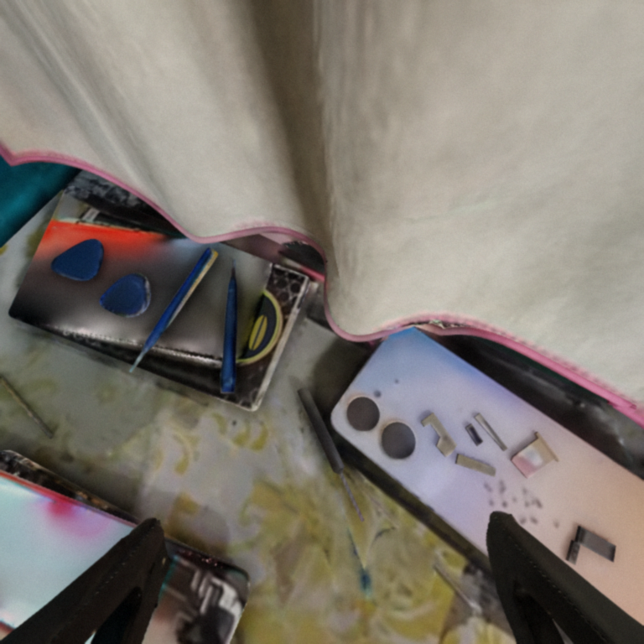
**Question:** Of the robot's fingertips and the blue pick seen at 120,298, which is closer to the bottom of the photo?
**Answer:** the robot's fingertips

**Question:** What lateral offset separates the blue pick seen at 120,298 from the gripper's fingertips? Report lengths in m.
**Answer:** 0.131 m to the left

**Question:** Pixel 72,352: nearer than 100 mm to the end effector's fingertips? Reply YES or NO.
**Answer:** NO

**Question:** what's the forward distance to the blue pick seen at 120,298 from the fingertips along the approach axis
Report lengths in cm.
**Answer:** 13.0 cm

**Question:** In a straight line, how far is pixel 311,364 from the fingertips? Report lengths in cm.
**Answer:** 10.6 cm

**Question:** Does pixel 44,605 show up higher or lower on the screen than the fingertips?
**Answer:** lower

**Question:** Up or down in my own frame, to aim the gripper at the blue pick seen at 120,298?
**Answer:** up

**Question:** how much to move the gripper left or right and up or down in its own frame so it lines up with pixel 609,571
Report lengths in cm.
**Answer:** 12.7 cm to the right, then 6.7 cm down

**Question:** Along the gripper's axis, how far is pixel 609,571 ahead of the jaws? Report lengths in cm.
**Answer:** 3.0 cm

